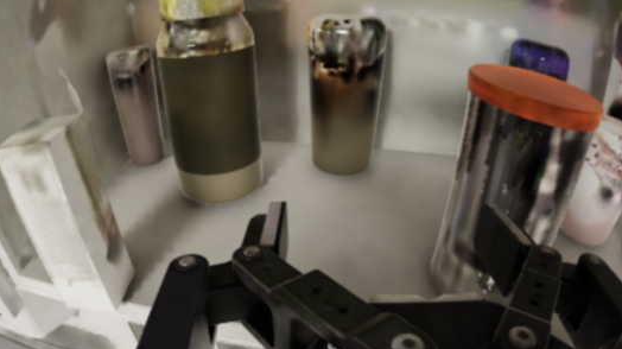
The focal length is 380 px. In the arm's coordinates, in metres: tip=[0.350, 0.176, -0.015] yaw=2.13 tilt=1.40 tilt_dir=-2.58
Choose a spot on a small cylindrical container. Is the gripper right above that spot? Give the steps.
Small cylindrical container: at (145, 147)
Going straight down, the gripper lands at: (362, 323)
Offset right in the image ≈ -0.198 m
Offset up in the image ≈ 0.192 m
Image right, in the arm's axes = (cos(yaw), sin(yaw)) = (cos(2.13), sin(2.13)) = (-0.531, 0.848)
Image up, in the arm's axes = (-sin(yaw), cos(yaw)) = (-0.848, -0.531)
Move = offset right * image right + offset up * image up = -0.198 * (-0.531, 0.848) + 0.192 * (-0.848, -0.531) = (-0.058, -0.270) m
Goal = tip + move = (0.350, 0.176) + (-0.058, -0.270) = (0.292, -0.094) m
Length of the move = sqrt((-0.058)^2 + (-0.270)^2) = 0.276 m
Lined up (within 0.02 m)? 0.276 >= 0.02, so no
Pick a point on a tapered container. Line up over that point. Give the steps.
Tapered container: at (351, 42)
Going straight down, the gripper lands at: (362, 323)
Offset right in the image ≈ 0.002 m
Offset up in the image ≈ 0.164 m
Image right, in the arm's axes = (cos(yaw), sin(yaw)) = (cos(2.13), sin(2.13)) = (-0.531, 0.848)
Image up, in the arm's axes = (-sin(yaw), cos(yaw)) = (-0.848, -0.531)
Move = offset right * image right + offset up * image up = 0.002 * (-0.531, 0.848) + 0.164 * (-0.848, -0.531) = (-0.140, -0.085) m
Goal = tip + move = (0.350, 0.176) + (-0.140, -0.085) = (0.210, 0.091) m
Length of the move = sqrt((-0.140)^2 + (-0.085)^2) = 0.164 m
Lined up before the move (within 0.02 m)? 0.164 >= 0.02, so no
